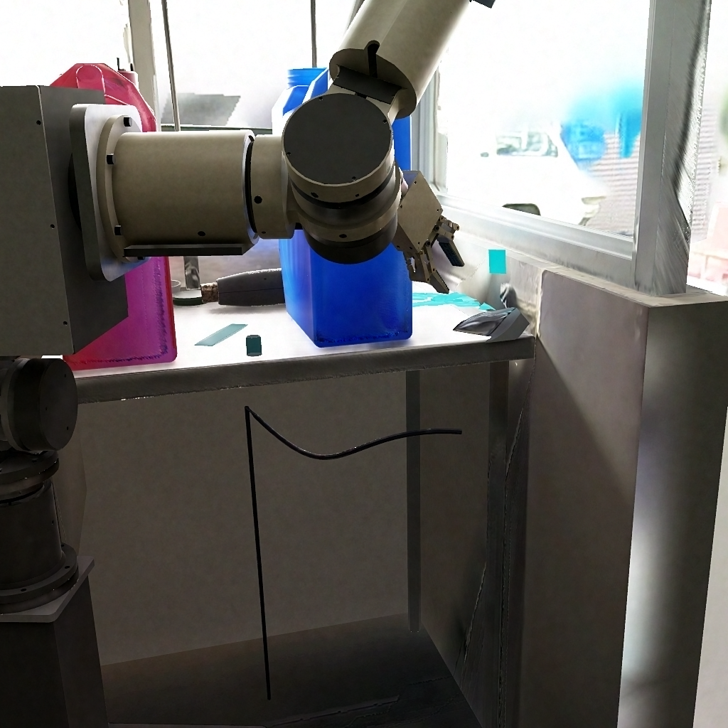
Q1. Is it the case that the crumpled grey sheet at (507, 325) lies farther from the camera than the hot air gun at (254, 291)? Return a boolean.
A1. False

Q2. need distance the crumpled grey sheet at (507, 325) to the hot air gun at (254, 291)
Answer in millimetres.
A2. 498

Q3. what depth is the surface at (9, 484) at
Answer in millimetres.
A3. 943

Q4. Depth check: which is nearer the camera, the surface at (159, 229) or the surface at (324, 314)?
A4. surface at (159, 229)

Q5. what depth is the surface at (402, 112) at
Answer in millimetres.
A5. 852

